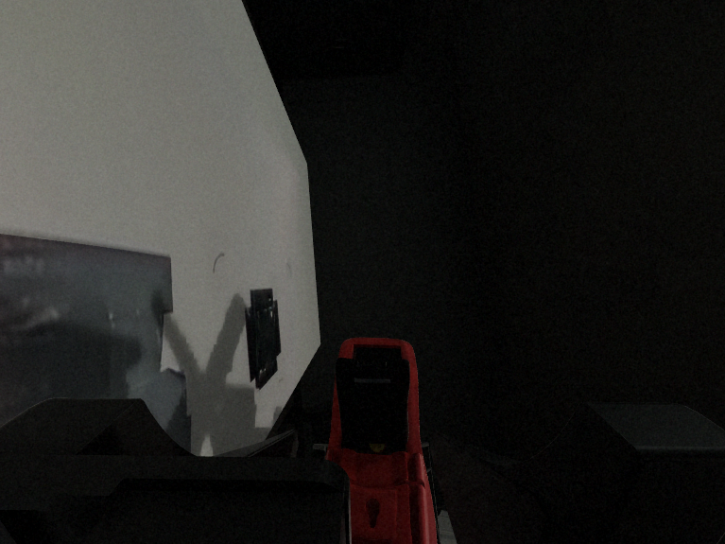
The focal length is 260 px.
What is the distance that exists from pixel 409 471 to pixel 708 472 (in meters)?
0.18

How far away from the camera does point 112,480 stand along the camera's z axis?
0.03 m

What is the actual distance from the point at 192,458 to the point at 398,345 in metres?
0.24

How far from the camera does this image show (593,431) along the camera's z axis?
0.144ft

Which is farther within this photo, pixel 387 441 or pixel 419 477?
pixel 387 441

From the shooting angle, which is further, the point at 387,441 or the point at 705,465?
the point at 387,441

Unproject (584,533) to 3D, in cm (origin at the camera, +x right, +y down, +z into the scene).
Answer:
(4.0, 4.9, 4.5)

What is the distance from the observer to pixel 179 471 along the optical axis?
3.4 cm

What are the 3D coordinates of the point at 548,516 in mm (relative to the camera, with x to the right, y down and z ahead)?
(40, 54, 53)

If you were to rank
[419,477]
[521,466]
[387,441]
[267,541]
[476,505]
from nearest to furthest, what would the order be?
[267,541] < [521,466] < [476,505] < [419,477] < [387,441]

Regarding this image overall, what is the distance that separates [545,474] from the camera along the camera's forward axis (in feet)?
0.18

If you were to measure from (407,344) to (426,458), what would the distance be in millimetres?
126

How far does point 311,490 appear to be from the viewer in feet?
0.11

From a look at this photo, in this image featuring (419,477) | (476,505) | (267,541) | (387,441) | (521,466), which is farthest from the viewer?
(387,441)

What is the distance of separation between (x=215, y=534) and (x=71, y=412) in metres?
0.04

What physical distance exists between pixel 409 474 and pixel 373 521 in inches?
1.37

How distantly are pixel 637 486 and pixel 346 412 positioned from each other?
0.533 feet

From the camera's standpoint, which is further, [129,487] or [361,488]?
[361,488]

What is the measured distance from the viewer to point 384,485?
0.17 meters

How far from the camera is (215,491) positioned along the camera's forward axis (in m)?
0.03

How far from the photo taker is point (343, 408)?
173 millimetres

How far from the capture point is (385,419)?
0.579 ft

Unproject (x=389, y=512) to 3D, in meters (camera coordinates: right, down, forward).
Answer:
(0.017, 0.153, 0.153)
